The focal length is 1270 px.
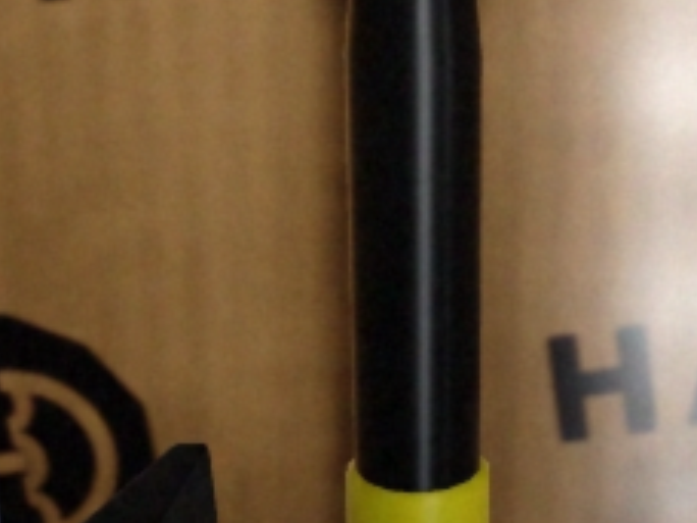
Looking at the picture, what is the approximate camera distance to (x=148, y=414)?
13.9 cm

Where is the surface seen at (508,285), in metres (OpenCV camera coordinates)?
(0.017, 0.003, 0.131)

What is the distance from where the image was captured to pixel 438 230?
11.7 centimetres

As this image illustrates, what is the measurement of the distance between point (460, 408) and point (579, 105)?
0.032 metres

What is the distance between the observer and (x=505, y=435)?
137 mm

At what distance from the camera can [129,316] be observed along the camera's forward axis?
0.446 feet

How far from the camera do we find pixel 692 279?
129 millimetres

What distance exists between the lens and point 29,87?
129mm

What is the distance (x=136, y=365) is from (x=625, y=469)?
53mm

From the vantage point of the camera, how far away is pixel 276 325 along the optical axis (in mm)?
135

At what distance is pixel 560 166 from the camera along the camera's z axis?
0.416 ft

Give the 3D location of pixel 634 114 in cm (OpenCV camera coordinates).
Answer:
(2.8, -1.5, 12.4)

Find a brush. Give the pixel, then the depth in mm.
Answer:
[417,65], 112 mm
